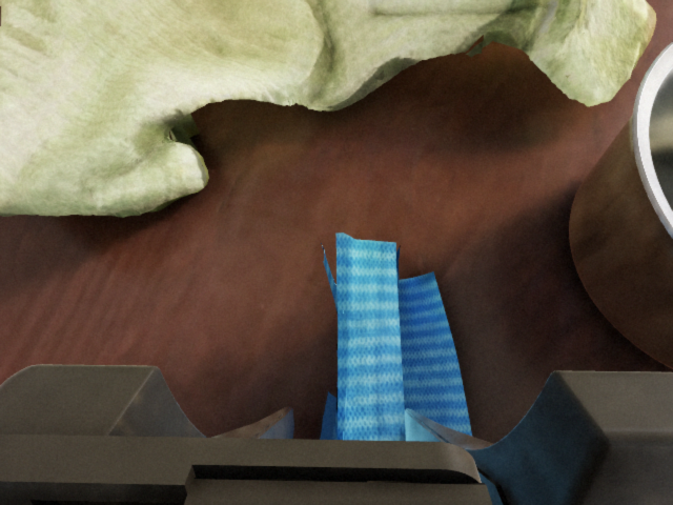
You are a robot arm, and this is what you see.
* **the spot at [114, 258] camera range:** 22.0 centimetres.
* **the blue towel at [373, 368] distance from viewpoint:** 13.4 centimetres.
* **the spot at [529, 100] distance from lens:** 23.9 centimetres.
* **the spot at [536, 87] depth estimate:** 24.2 centimetres.
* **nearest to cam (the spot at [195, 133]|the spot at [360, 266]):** The spot at [360, 266].
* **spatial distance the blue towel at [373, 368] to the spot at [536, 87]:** 21.6 centimetres.
